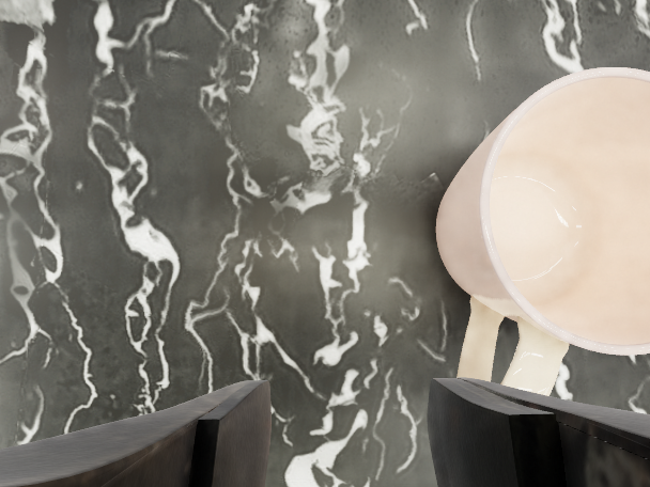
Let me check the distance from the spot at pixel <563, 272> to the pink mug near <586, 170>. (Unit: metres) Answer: 0.050 metres
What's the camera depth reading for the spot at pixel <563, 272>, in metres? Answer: 0.232 metres
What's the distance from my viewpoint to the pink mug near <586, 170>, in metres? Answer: 0.219 metres
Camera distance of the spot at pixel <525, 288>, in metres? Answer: 0.232 metres
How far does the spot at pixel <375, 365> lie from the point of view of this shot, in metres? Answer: 0.235 metres
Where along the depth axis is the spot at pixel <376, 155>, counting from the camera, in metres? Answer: 0.242 metres
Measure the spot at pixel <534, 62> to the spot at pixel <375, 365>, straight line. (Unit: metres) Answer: 0.175 metres
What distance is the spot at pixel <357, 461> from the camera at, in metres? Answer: 0.233 metres
